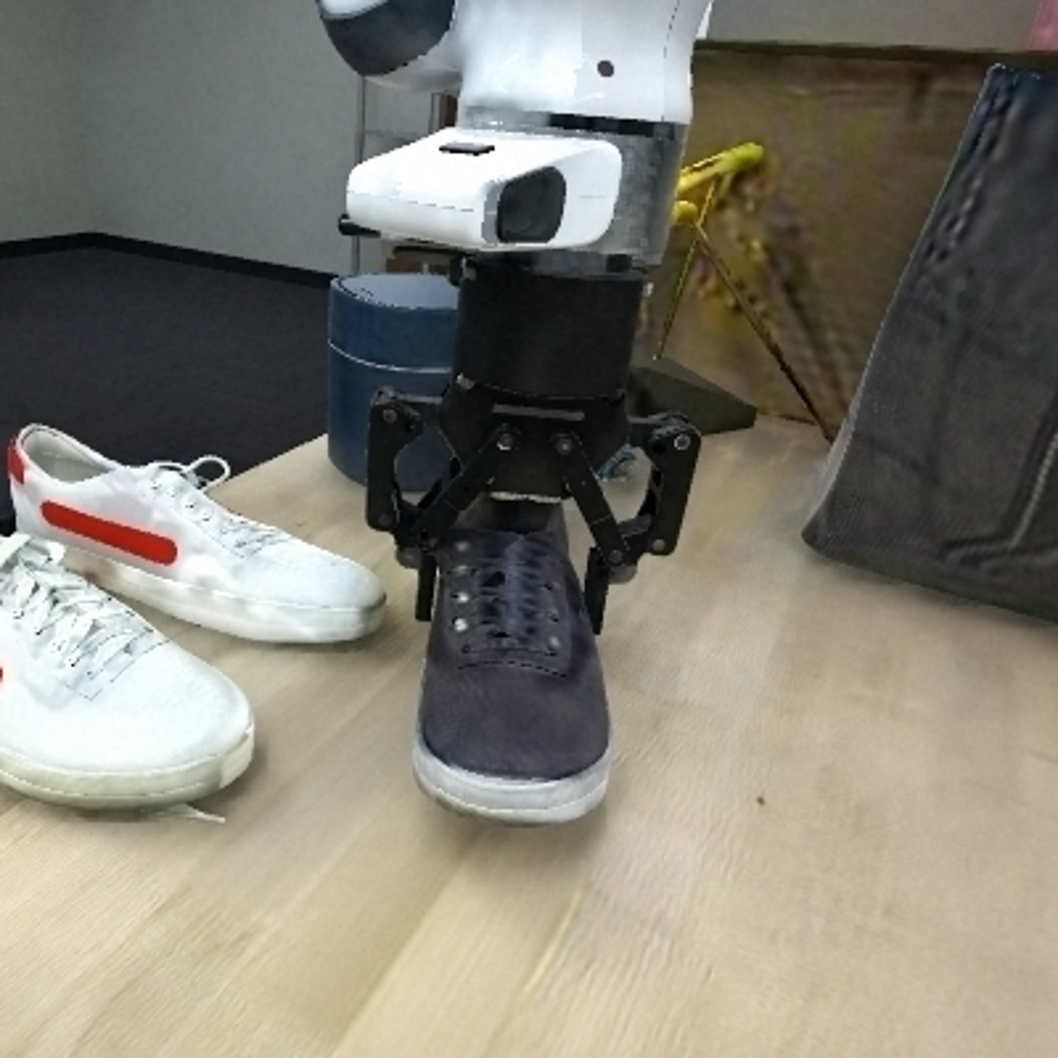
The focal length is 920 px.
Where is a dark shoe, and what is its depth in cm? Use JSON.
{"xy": [488, 733], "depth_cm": 33.7}
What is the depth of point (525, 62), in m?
0.317
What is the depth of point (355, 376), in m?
0.670
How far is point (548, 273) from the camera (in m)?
0.347
